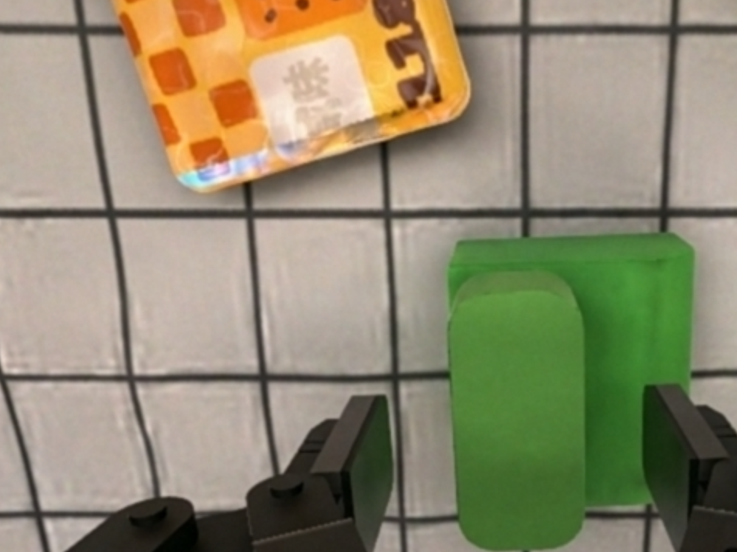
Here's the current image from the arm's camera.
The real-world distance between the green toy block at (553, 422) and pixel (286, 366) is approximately 3.6 inches.
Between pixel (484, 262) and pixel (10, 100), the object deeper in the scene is pixel (10, 100).
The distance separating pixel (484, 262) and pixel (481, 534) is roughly 2.5 inches.
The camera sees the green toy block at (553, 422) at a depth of 6.0 inches.
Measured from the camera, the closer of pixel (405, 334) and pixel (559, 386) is pixel (559, 386).
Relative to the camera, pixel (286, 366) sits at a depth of 8.6 inches.
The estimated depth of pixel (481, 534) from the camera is 6.3 inches.
